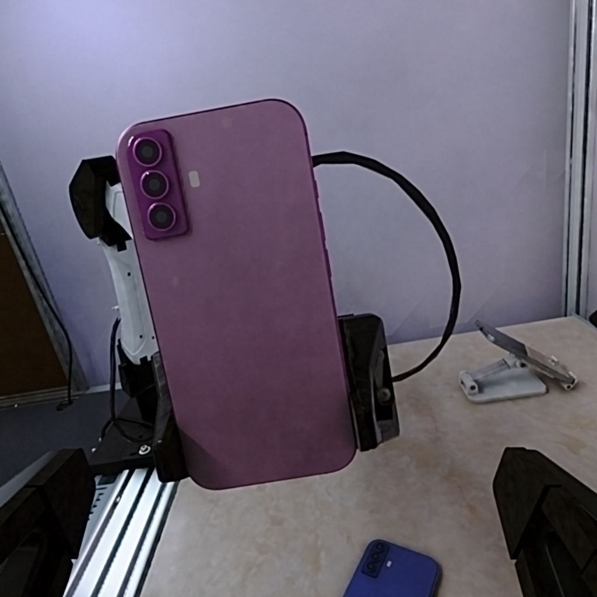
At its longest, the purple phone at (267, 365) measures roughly 146 millimeters.
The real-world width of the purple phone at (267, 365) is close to 71 millimeters.
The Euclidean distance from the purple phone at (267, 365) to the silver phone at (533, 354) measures 597 millimeters.
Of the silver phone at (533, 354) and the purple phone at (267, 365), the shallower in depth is the purple phone.
